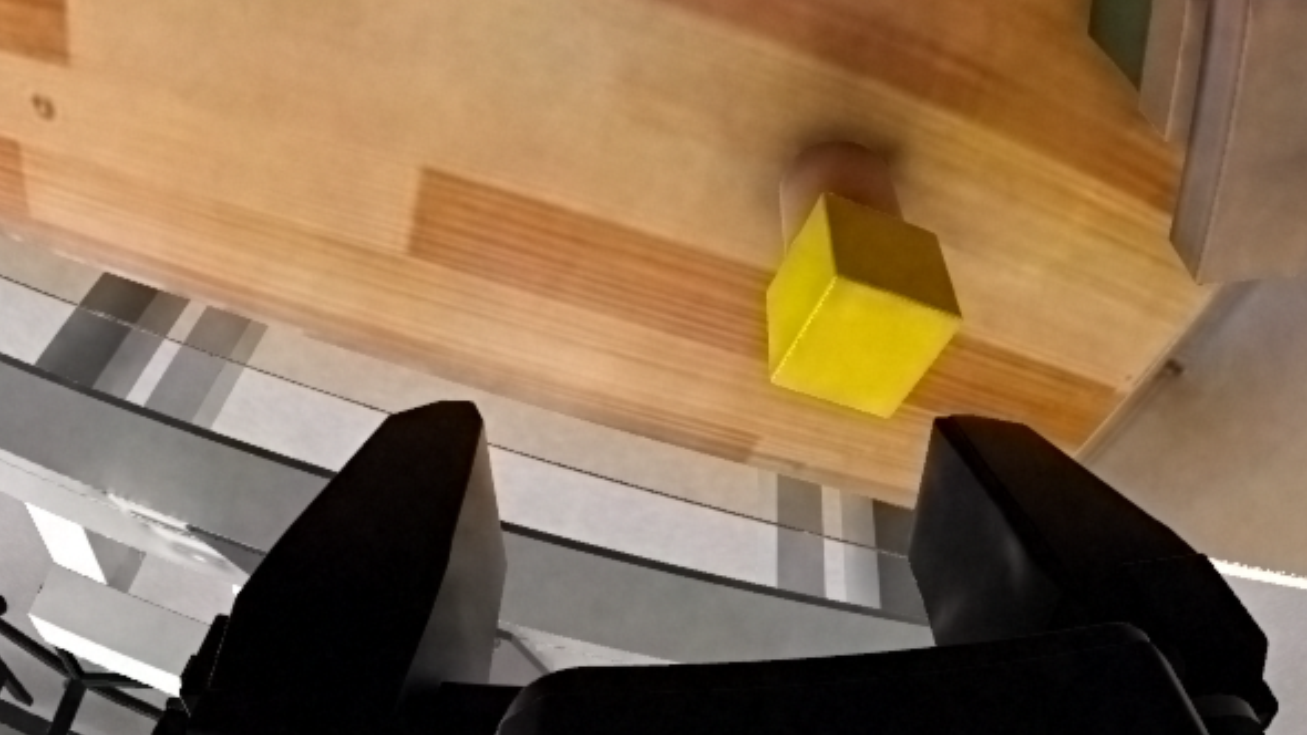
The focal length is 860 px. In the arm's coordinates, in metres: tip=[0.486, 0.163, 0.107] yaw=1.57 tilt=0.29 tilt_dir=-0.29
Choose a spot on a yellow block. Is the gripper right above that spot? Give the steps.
Yellow block: at (869, 284)
Spot straight below the gripper: (719, 79)
Offset right in the image ≈ 0.028 m
Offset up in the image ≈ -0.011 m
Image right, in the arm's axes = (cos(yaw), sin(yaw)) = (cos(1.57), sin(1.57)) = (0.001, 1.000)
Image up, in the arm's axes = (-sin(yaw), cos(yaw)) = (-1.000, 0.001)
Move = offset right × image right + offset up × image up = 0.028 × (0.001, 1.000) + (-0.011) × (-1.000, 0.001) = (0.011, 0.028) m
Target = tip + move = (0.486, 0.163) + (0.011, 0.028) = (0.497, 0.191) m
Length of the move = √(0.011² + 0.028²) = 0.030 m
Lined up (within 0.02 m)? 0.030 ≥ 0.02, so no
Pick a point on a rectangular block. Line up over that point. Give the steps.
Rectangular block: at (1248, 80)
Spot straight below the gripper: (719, 79)
Offset right in the image ≈ 0.086 m
Offset up in the image ≈ 0.038 m
Image right, in the arm's axes = (cos(yaw), sin(yaw)) = (cos(1.57), sin(1.57)) = (0.001, 1.000)
Image up, in the arm's axes = (-sin(yaw), cos(yaw)) = (-1.000, 0.001)
Move = offset right × image right + offset up × image up = 0.086 × (0.001, 1.000) + 0.038 × (-1.000, 0.001) = (-0.038, 0.086) m
Target = tip + move = (0.486, 0.163) + (-0.038, 0.086) = (0.448, 0.249) m
Length of the move = √((-0.038)² + 0.086²) = 0.094 m
Lined up before moving (within 0.02 m)? 0.094 ≥ 0.02, so no
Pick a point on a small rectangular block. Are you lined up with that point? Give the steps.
Small rectangular block: at (1168, 23)
Spot straight below the gripper: (719, 79)
Offset right in the image ≈ 0.081 m
Offset up in the image ≈ 0.038 m
Image right, in the arm's axes = (cos(yaw), sin(yaw)) = (cos(1.57), sin(1.57)) = (0.001, 1.000)
Image up, in the arm's axes = (-sin(yaw), cos(yaw)) = (-1.000, 0.001)
Move = offset right × image right + offset up × image up = 0.081 × (0.001, 1.000) + 0.038 × (-1.000, 0.001) = (-0.038, 0.081) m
Target = tip + move = (0.486, 0.163) + (-0.038, 0.081) = (0.448, 0.244) m
Length of the move = √((-0.038)² + 0.081²) = 0.089 m
Lined up (within 0.02 m)? 0.089 ≥ 0.02, so no
